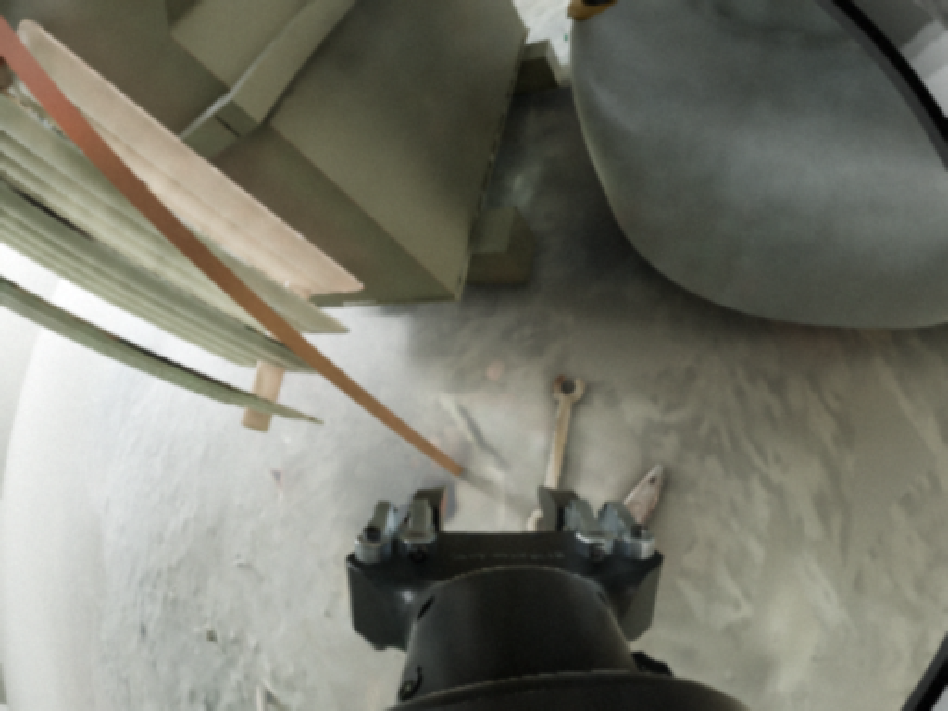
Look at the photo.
<question>How far in front of the end effector tip, along its axis, is the point at (634,136) in m? Round it.</question>
<answer>0.04 m</answer>
<question>Give me the in-plane correction for aiming the gripper at the point at (330,128). [m] Round it.</question>
<answer>Left 0.13 m, up 0.26 m</answer>
<question>Along the approach vector, what's the offset from the TCP to the spanner at (554,456) in m? Round it.</question>
<answer>0.22 m</answer>
<question>What advance is still needed to bring the fingertips level with the point at (506,252) in m? Round it.</question>
<answer>0.26 m</answer>
